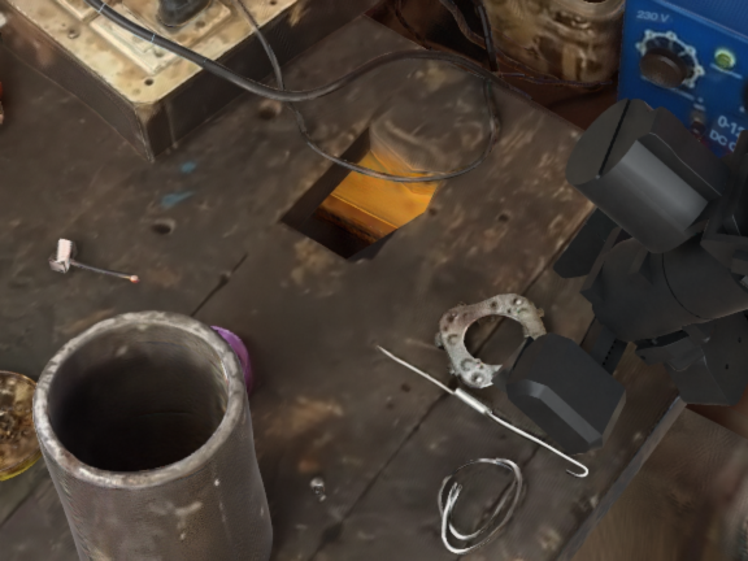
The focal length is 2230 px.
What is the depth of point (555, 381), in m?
1.20
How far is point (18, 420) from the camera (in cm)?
133.2
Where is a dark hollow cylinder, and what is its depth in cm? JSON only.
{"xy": [121, 487], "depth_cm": 113.2}
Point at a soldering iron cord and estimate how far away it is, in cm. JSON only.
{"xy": [148, 34], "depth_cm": 137.2}
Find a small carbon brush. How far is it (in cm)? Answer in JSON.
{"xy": [65, 251], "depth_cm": 140.2}
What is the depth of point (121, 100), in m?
1.42
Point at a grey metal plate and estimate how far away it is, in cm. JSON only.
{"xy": [455, 348], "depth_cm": 135.3}
